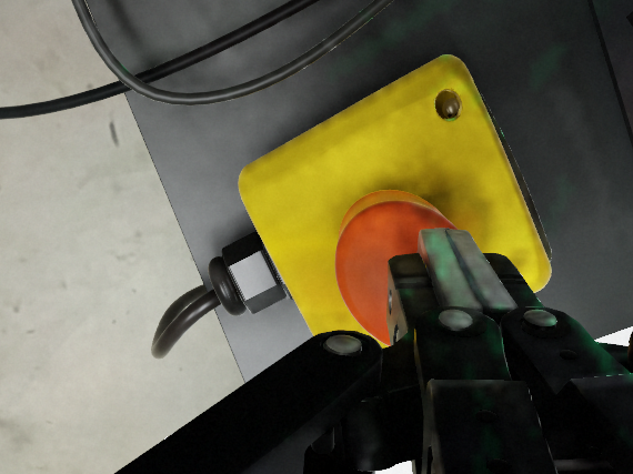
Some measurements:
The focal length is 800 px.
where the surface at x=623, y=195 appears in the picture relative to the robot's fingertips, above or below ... above
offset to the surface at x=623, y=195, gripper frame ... 91 mm right; 25 mm down; 113 mm forward
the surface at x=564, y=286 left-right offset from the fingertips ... 72 mm right
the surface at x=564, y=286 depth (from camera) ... 291 mm
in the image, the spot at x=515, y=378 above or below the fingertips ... below
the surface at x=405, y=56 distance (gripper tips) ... 129 mm
